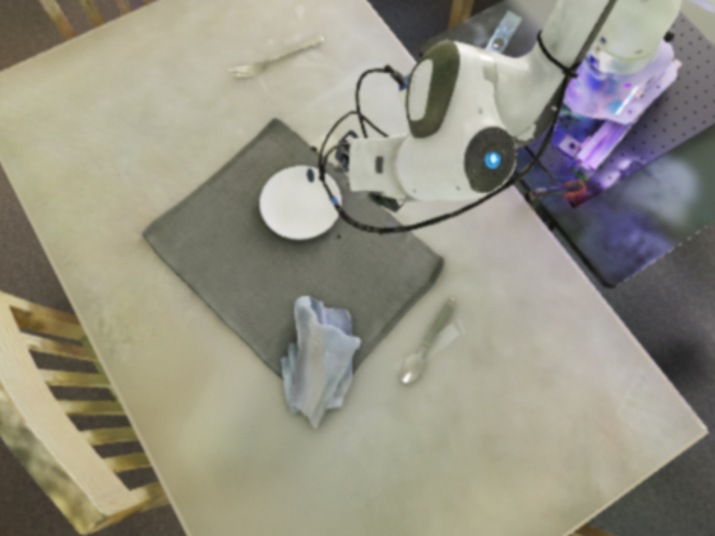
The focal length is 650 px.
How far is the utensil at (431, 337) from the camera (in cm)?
108.6
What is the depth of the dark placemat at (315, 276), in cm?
115.7
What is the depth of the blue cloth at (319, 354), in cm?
107.0
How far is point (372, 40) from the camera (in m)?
1.27
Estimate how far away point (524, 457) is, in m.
1.00
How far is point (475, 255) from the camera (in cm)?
111.4
